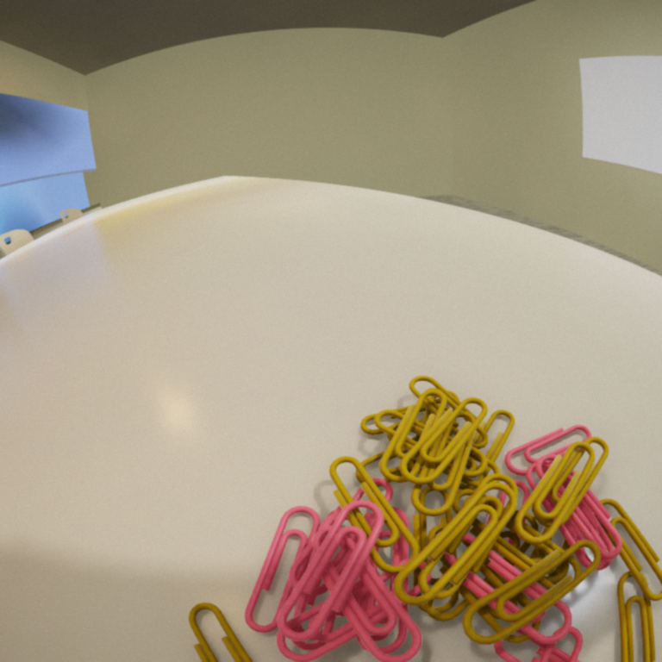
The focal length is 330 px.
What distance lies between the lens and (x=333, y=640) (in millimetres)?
37

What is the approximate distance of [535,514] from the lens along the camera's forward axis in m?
0.047

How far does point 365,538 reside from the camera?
0.164ft

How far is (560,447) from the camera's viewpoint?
0.066 meters

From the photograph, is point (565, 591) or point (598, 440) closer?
point (565, 591)

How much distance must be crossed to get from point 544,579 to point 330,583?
37 mm

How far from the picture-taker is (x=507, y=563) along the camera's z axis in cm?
4.2

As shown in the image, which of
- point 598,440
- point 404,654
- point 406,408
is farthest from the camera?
point 406,408

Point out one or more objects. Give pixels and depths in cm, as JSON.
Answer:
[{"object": "pink paper clip", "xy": [552, 639], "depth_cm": 2.8}, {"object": "yellow paper clip", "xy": [205, 655], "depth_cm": 3.5}]

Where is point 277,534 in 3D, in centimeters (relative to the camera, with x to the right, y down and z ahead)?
(-1.1, 4.1, 5.8)

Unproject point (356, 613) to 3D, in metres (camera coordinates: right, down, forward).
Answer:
(0.004, 0.044, 0.039)

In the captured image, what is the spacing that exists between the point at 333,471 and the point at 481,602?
0.130 ft

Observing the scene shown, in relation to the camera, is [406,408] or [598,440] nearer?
[598,440]

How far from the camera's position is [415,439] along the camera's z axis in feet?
0.247

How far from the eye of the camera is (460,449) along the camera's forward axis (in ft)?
0.211

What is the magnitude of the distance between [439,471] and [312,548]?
0.092ft

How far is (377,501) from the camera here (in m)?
0.058

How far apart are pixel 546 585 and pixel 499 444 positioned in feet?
0.127
